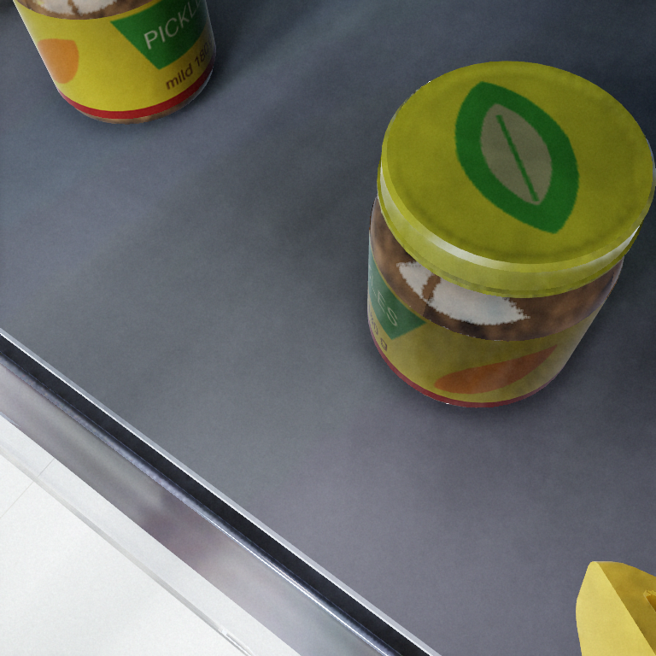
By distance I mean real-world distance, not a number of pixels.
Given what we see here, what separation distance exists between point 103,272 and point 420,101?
13.4 cm

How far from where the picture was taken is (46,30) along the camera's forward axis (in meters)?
0.241

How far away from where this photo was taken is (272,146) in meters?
0.273

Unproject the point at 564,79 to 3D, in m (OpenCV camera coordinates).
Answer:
(0.058, -0.061, 0.172)

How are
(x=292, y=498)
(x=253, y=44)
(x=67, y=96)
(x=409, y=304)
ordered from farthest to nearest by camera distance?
1. (x=253, y=44)
2. (x=67, y=96)
3. (x=292, y=498)
4. (x=409, y=304)

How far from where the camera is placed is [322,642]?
20.3cm

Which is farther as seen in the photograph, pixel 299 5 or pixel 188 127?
pixel 299 5

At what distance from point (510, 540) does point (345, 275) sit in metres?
0.102

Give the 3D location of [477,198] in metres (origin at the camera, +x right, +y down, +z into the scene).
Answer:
(0.034, -0.029, 0.157)

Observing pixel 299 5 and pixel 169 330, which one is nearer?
pixel 169 330

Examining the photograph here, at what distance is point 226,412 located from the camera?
0.730ft

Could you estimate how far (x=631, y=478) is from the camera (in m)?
0.208

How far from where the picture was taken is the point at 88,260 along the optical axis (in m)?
0.251

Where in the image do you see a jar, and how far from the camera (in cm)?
(453, 290), 16.5 cm

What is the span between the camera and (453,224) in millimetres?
154

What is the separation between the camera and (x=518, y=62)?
17.5 cm

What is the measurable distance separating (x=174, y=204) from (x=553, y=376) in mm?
149

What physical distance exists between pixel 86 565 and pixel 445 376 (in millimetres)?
253
